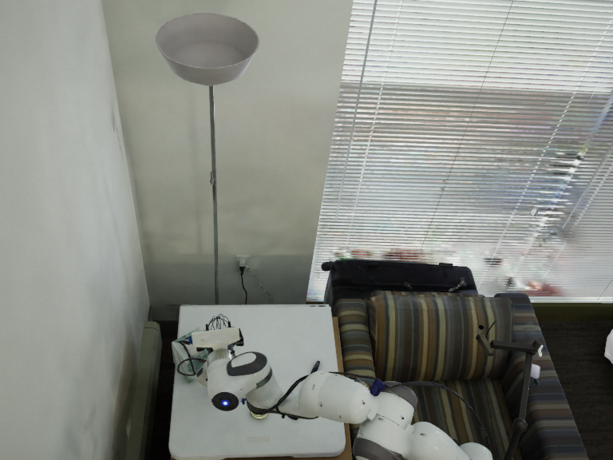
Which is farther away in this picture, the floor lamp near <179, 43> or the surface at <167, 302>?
The surface at <167, 302>.

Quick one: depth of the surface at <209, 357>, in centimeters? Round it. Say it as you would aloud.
One hundred seventy-six centimetres.

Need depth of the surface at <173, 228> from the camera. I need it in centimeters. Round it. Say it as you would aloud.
Two hundred seventy-one centimetres.

